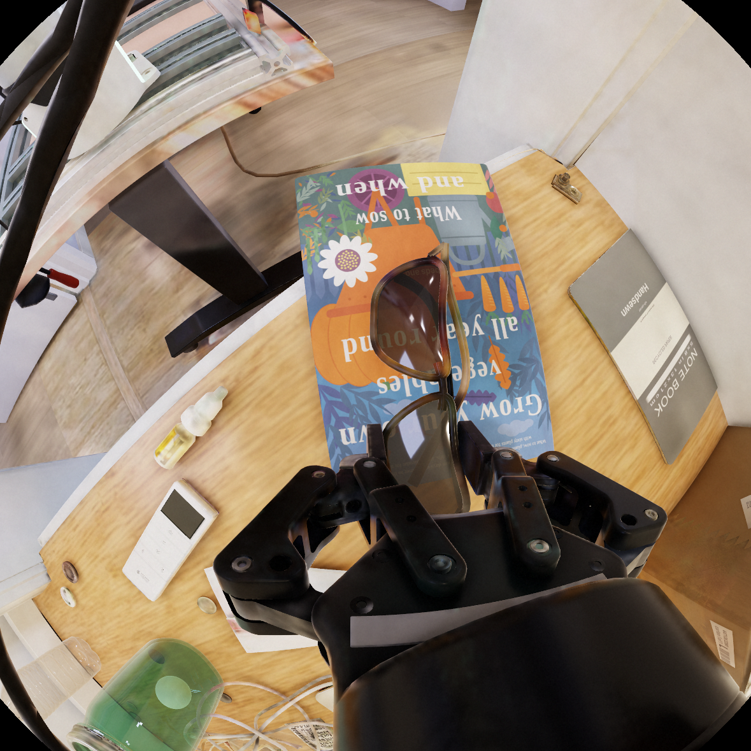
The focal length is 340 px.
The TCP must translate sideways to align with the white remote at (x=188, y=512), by 16.8 centimetres left.
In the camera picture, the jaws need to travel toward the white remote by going down.
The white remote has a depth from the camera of 22.6 centimetres.
